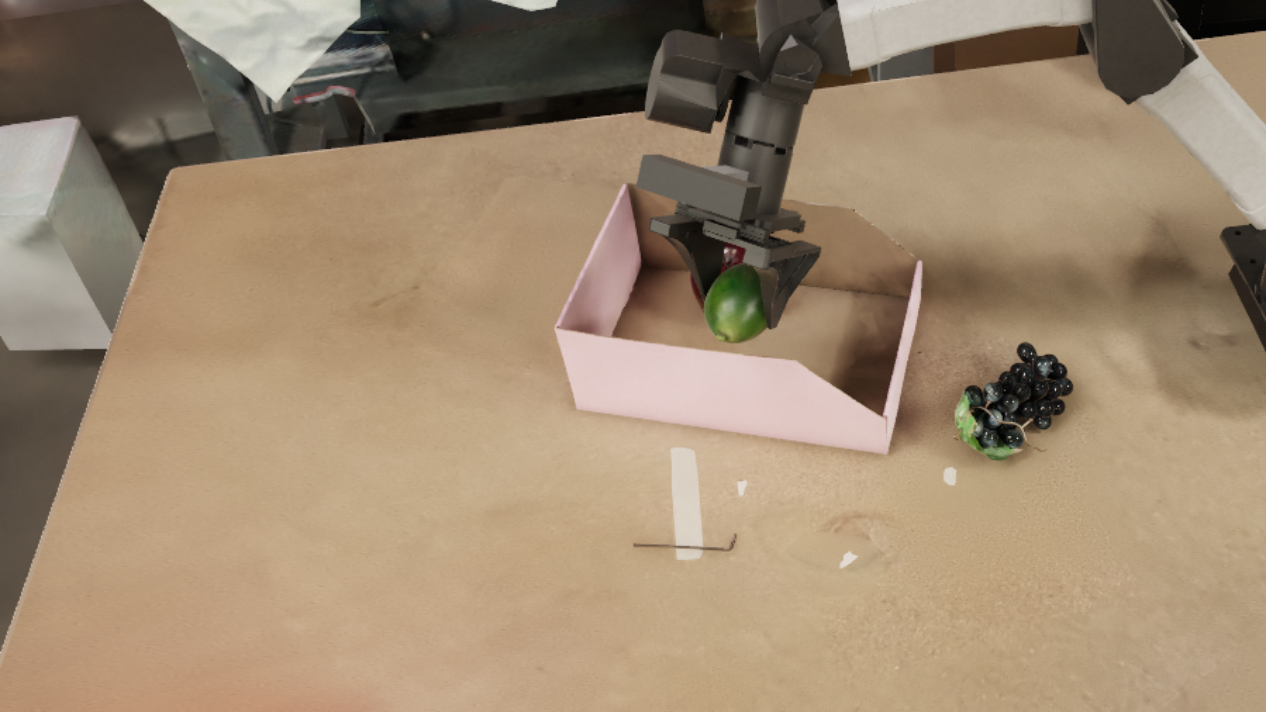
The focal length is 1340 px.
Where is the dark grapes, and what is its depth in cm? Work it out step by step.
Position in the image: (989, 407)
Opposite edges: (987, 456), (1036, 354)
Apparent size = √((1036 - 987)² + (456 - 354)²) = 113 px
True size ≈ 10.6 cm
Distance = focal length · true size / apparent size = 1340 · 10.6 / 113 = 125.7 cm
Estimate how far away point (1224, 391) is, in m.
1.26
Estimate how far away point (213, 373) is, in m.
1.39
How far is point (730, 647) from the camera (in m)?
1.11
